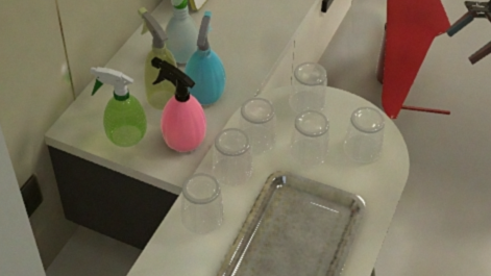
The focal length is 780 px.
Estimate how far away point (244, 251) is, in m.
1.440
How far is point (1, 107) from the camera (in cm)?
145.3
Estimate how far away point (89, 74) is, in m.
1.730
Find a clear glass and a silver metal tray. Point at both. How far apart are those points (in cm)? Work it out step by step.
Clear glass: pixel (309, 132), depth: about 153.9 cm
Silver metal tray: pixel (283, 266), depth: about 142.5 cm
Offset across the image: about 24.3 cm
Depth offset = 153.9 - 142.5 = 11.4 cm
Total distance = sqrt(offset across the image^2 + depth offset^2) = sqrt(24.3^2 + 11.4^2) = 26.8 cm
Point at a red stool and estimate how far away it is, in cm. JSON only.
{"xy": [424, 8], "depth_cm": 230.4}
